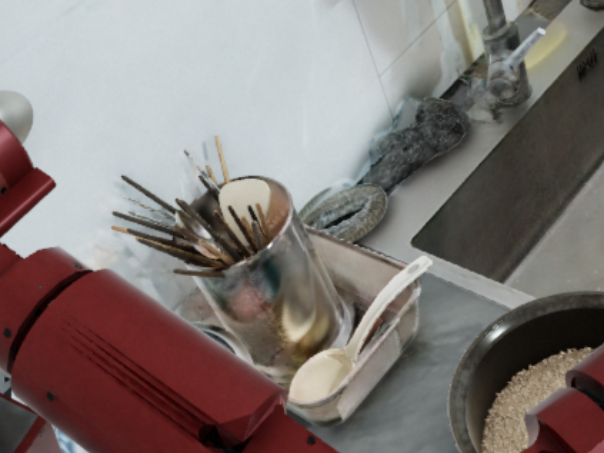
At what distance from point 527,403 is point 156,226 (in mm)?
381

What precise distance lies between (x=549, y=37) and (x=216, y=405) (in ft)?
3.271

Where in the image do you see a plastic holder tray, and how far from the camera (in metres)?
(364, 379), 0.886 metres

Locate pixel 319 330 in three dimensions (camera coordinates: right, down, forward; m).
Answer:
(0.017, 0.106, 0.930)

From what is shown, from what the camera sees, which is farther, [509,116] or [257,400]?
[509,116]

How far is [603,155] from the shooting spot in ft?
4.244

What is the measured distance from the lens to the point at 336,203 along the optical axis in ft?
3.589

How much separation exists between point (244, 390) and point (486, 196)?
32.19 inches

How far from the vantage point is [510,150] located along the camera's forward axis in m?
1.132

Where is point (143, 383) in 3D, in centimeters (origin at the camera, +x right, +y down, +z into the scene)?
(-6.0, 5.9, 34.8)

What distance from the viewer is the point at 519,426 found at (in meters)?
0.784

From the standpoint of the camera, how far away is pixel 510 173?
1147 mm

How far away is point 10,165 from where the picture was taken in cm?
42.4

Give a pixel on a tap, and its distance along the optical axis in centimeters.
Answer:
(497, 47), 109.1 centimeters

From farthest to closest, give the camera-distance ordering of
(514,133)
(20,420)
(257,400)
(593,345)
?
1. (514,133)
2. (593,345)
3. (20,420)
4. (257,400)

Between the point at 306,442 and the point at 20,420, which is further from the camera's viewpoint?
the point at 20,420

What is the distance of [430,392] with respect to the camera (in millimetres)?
893

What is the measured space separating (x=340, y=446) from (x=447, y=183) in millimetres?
359

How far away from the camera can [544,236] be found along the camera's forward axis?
1229 millimetres
